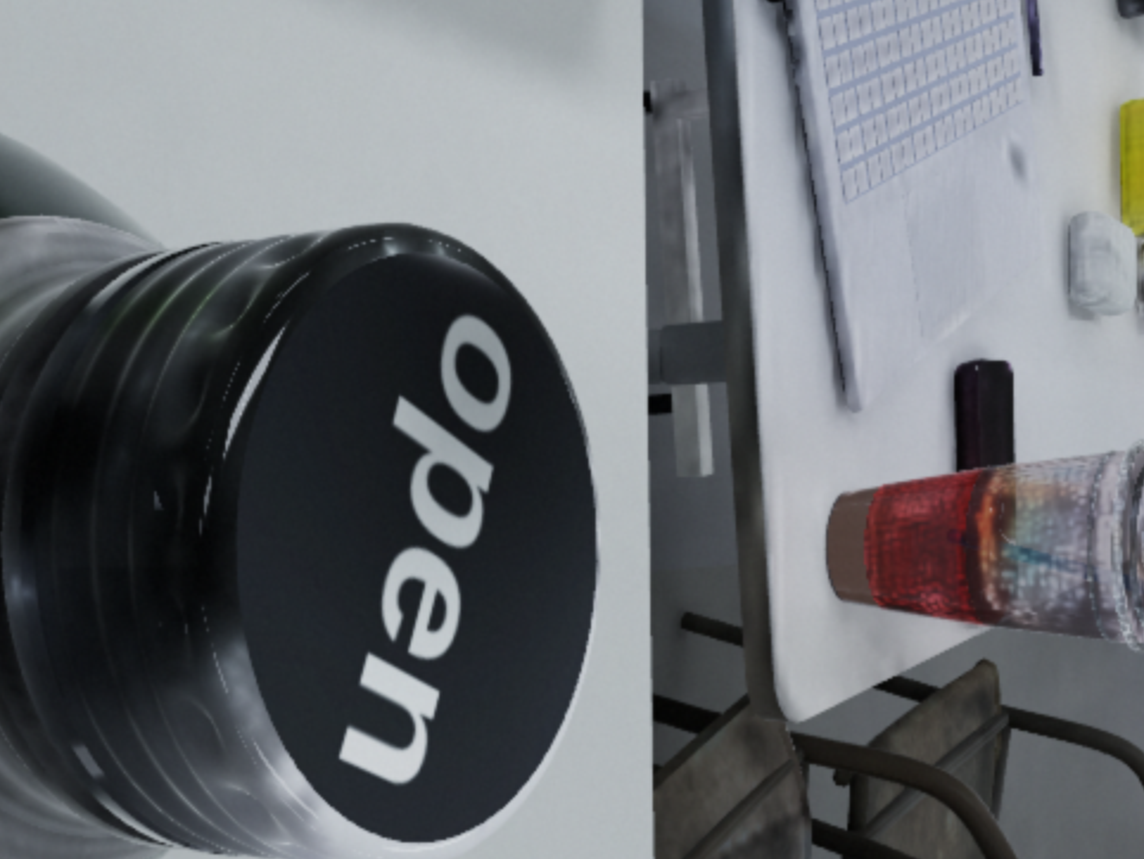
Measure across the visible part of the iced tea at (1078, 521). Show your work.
Physical span ~ 8.7 cm
Endpoints: (1076, 456), (1083, 638)
Apparent span = sqrt((1083 - 1076)**2 + (638 - 456)**2) = 182 px
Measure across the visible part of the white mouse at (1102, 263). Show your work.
Physical span ~ 7.8 cm
Endpoints: (1102, 213), (1102, 315)
Apparent span = 315 - 213 = 102 px
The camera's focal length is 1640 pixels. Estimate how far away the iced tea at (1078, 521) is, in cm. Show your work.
Distance from the camera = focal length * physical span / apparent span = 1640 * 8.7 / 182 = 78.4 cm
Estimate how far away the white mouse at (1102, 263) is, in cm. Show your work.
Distance from the camera = focal length * physical span / apparent span = 1640 * 7.8 / 102 = 125.4 cm
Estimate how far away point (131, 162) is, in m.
0.307
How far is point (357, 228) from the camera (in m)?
0.090
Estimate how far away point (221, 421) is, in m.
0.080
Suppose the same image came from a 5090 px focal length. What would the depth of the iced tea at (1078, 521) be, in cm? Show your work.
Distance from the camera = focal length * physical span / apparent span = 5090 * 8.7 / 182 = 243.3 cm
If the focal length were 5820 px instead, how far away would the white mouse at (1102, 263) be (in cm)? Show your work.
Distance from the camera = focal length * physical span / apparent span = 5820 * 7.8 / 102 = 445.1 cm
